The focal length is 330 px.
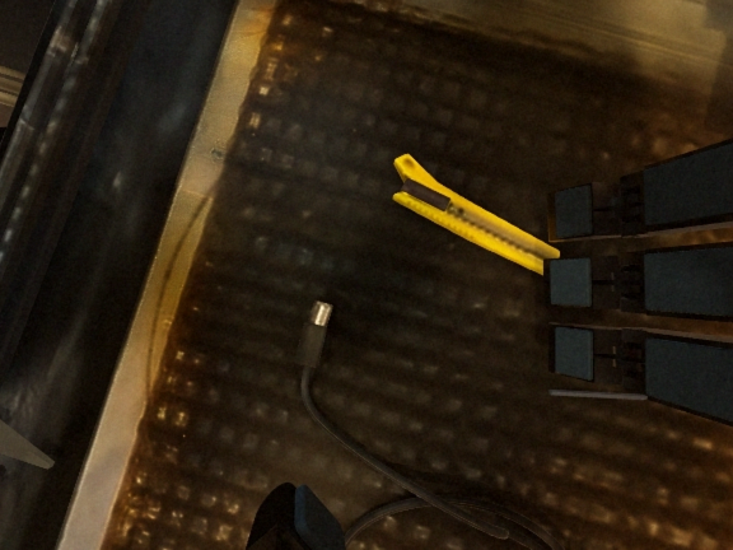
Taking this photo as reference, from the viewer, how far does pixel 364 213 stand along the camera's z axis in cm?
19.8

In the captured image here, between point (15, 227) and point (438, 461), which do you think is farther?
point (438, 461)

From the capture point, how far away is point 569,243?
0.20m

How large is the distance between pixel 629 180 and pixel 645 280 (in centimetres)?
4.5

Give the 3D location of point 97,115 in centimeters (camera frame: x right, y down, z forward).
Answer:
(-13.1, -7.7, 15.4)

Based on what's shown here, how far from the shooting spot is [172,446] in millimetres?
187

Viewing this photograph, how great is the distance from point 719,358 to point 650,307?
0.086 ft

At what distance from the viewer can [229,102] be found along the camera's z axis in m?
0.20

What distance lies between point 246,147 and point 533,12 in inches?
7.77

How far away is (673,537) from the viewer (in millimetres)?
188

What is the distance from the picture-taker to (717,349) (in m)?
0.11

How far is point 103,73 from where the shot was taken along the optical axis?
6.08 inches

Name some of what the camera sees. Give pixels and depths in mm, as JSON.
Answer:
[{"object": "long thin cable", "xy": [306, 346], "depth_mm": 180}, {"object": "yellow utility knife", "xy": [527, 253], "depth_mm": 192}]

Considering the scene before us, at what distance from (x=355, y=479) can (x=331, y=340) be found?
7.9cm

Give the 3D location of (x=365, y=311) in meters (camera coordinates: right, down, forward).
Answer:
(-0.001, 0.021, 0.194)

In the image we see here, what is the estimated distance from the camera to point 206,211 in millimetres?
197

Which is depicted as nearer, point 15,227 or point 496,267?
point 15,227
